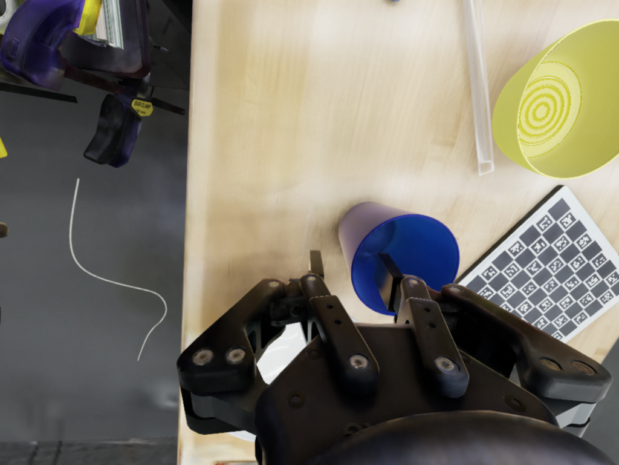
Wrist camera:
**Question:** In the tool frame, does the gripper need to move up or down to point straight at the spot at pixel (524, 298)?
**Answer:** down

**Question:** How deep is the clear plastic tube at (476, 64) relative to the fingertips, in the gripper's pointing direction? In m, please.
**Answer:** 0.106 m

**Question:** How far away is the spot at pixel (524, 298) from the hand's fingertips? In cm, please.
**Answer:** 29.0 cm

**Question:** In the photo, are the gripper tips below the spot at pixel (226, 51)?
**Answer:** yes

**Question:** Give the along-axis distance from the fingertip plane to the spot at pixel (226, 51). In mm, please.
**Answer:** 94 mm

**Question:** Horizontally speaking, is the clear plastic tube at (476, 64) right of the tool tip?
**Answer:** yes

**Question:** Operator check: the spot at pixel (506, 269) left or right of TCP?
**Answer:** right

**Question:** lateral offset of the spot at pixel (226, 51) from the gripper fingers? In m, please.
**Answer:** left by 0.095 m

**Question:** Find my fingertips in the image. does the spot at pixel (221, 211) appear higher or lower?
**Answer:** higher

